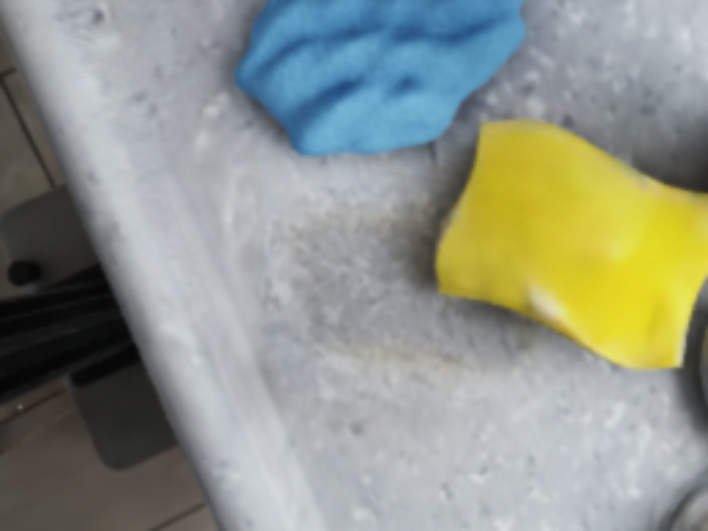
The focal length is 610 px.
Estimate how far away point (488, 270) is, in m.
0.234
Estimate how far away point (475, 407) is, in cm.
25.9
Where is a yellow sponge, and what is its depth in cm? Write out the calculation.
Position in the image: (526, 249)
Opposite edges: (460, 194), (699, 290)
Apparent size = sqrt((699 - 460)**2 + (290 - 194)**2) = 258 px
Physical size ~ 10.2 cm
Distance from the camera = focal length * physical size / apparent size = 610 * 10.2 / 258 = 24.1 cm
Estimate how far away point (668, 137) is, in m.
0.260
